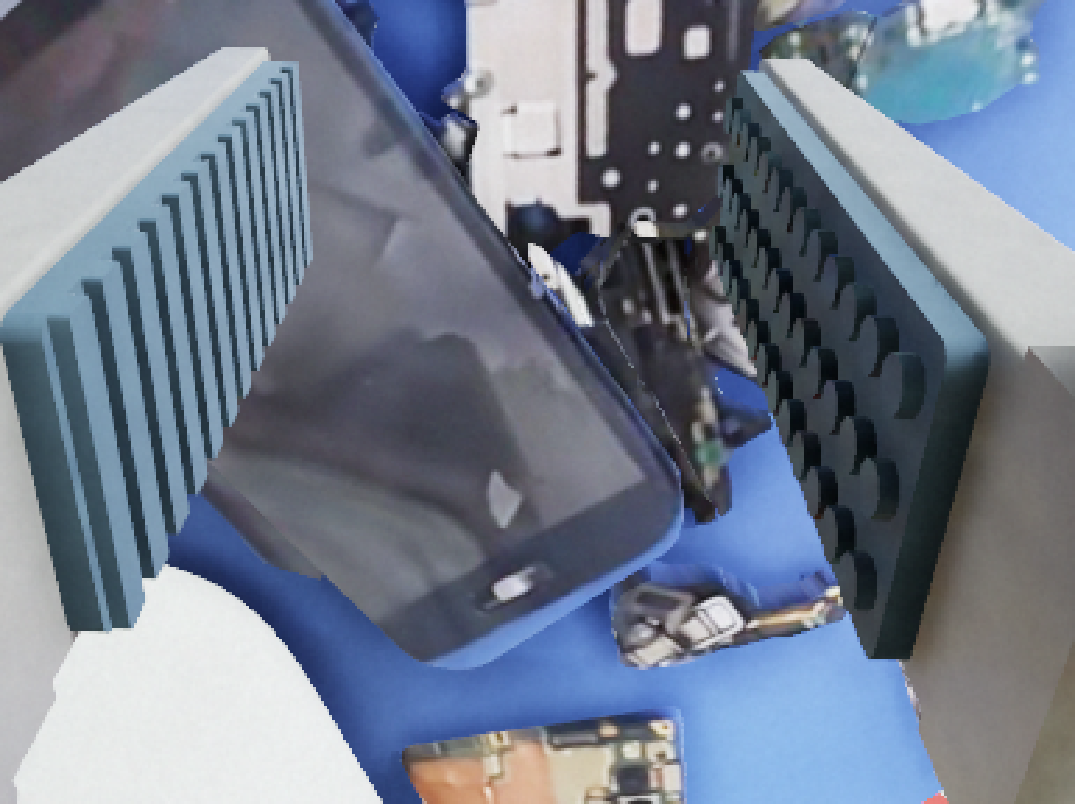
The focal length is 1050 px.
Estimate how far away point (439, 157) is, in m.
0.160
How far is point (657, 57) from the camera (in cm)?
15.5
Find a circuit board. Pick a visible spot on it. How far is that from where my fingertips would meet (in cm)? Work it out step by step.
Where the fingertips would meet: at (510, 165), depth ≈ 9.9 cm
Circuit board: at (512, 802), depth ≈ 23.0 cm
Forward = object depth − fingertip depth = 23.0 − 9.9 = 13.1 cm
Right of the fingertips ≈ 0.3 cm
Down from the fingertips ≈ 11.4 cm
Total distance = √(forward² + right² + down²) = √(13.1² + 0.3² + 11.4²) = 17.4 cm
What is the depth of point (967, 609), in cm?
4.8
